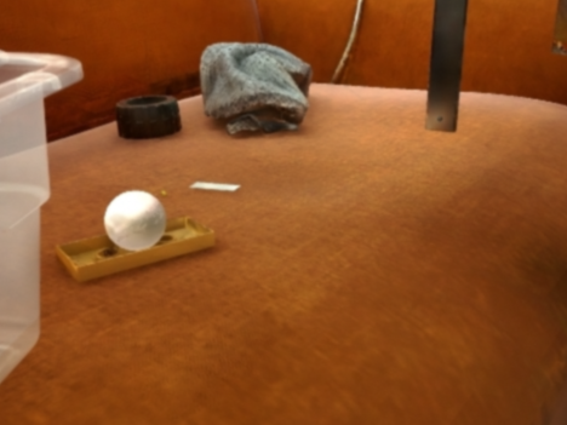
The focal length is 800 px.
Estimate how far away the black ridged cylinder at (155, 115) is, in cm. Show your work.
Real span ≈ 5.9 cm
Edge pixels: (116, 121), (179, 113)
Apparent span = √((179 − 116)² + (121 − 113)²) = 64 px
Distance from the camera = focal length × real span / apparent span = 800 × 5.9 / 64 = 73.8 cm
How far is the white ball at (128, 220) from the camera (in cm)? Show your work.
Real span ≈ 3.6 cm
Edge pixels: (104, 220), (165, 220)
Apparent span = 165 − 104 = 61 px
Distance from the camera = focal length × real span / apparent span = 800 × 3.6 / 61 = 47.2 cm
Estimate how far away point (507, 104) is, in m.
0.872
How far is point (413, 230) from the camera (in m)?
0.552
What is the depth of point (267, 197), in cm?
59.8
